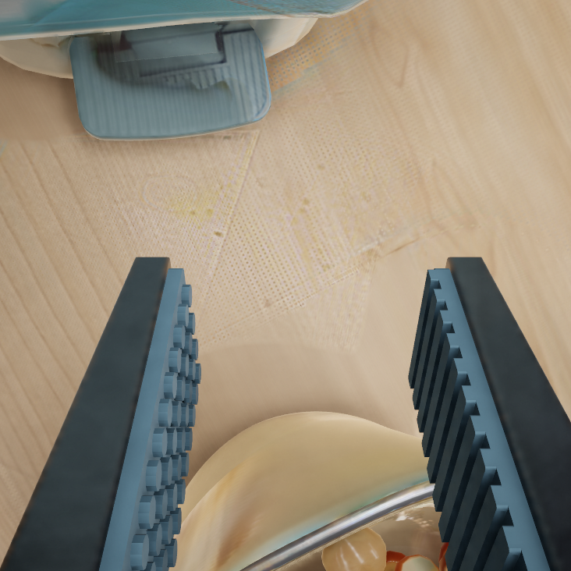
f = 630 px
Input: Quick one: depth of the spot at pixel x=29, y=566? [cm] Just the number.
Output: 5.3
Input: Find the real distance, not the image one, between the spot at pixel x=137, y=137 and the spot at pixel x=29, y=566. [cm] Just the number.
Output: 20.9
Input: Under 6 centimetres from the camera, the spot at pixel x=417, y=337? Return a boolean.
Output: false
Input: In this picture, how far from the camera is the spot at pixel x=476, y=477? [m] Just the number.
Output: 0.065
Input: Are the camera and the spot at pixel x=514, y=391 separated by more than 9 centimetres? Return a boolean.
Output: false
